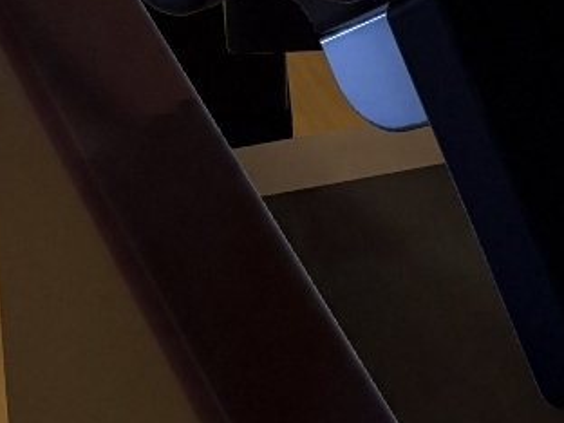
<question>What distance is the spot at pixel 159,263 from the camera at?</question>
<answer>35.9 centimetres.</answer>
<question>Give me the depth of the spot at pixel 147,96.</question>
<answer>38.5 centimetres.</answer>
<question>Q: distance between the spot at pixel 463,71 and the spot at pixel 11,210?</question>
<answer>8.3 centimetres.</answer>
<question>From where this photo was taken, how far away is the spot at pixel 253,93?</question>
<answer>109.9 centimetres.</answer>
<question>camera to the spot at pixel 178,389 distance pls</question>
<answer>34.6 centimetres.</answer>
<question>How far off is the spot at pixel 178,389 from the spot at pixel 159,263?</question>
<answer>1.7 centimetres.</answer>
